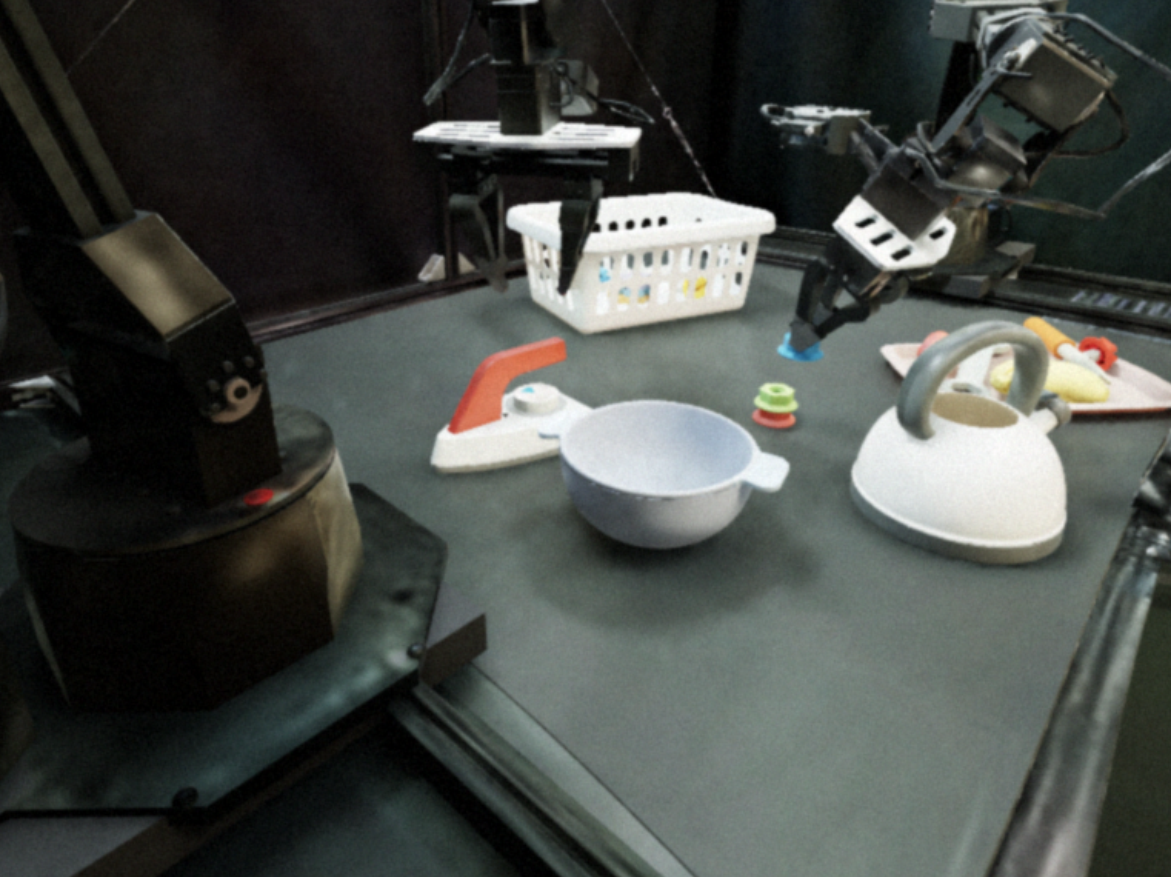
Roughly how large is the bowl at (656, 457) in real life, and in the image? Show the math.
True size ≈ 12.8 cm
Edges: (562, 473), (787, 473)
Size in the image = 787 - 562 = 225 px
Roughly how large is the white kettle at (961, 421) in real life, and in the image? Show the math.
True size ≈ 13.6 cm
Edges: (955, 559), (966, 326)
Size in the image = √((966 - 955)² + (559 - 326)²) = 233 px
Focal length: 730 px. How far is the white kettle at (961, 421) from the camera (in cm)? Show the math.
Depth = focal length × true size / size in the image = 730 × 13.6 / 233 = 42.6 cm
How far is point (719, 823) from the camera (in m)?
0.28
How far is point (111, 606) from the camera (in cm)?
26.5
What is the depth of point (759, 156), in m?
1.27
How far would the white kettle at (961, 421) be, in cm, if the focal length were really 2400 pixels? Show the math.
Depth = focal length × true size / size in the image = 2400 × 13.6 / 233 = 140.1 cm
